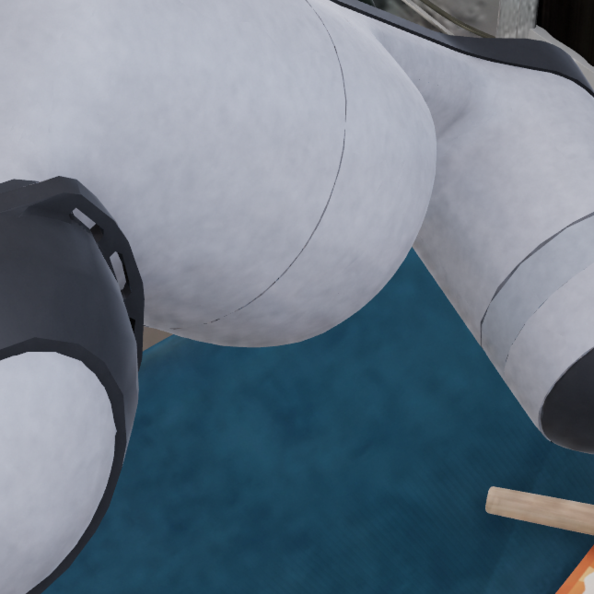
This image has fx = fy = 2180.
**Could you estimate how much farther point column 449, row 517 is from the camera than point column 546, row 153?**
~34.2 centimeters.

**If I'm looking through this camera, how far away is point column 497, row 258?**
~83.3 centimeters.

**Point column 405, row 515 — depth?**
~118.4 centimeters.

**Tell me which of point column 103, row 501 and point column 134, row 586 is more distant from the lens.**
Point column 134, row 586.

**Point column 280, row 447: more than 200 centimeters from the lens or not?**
No.

